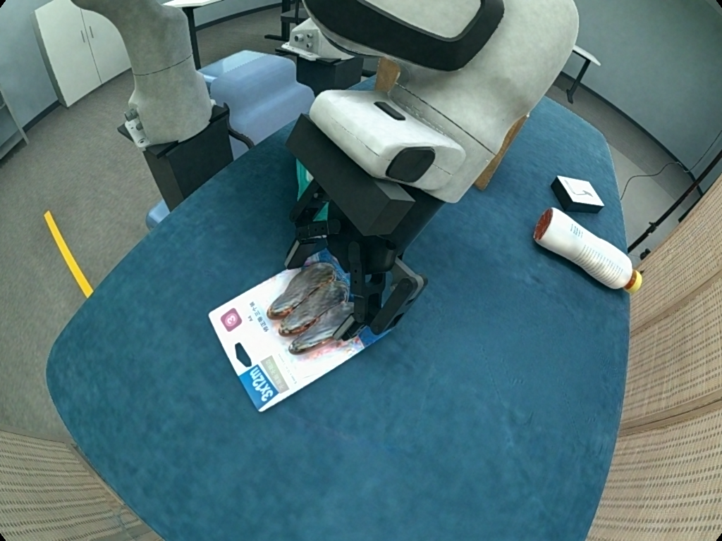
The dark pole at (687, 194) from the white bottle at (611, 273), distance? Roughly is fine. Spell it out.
Eighty-two centimetres.
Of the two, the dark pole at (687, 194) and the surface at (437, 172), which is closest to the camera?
The surface at (437, 172).
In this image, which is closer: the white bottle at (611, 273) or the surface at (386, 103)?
The surface at (386, 103).
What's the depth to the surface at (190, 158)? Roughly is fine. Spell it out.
Forty-nine centimetres.
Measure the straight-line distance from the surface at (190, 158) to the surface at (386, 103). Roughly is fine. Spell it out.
Forty-eight centimetres.
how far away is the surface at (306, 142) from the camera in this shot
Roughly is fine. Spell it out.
Eighteen centimetres.
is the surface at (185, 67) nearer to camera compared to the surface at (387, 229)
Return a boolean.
False
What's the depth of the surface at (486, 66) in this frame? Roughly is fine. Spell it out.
Fourteen centimetres.
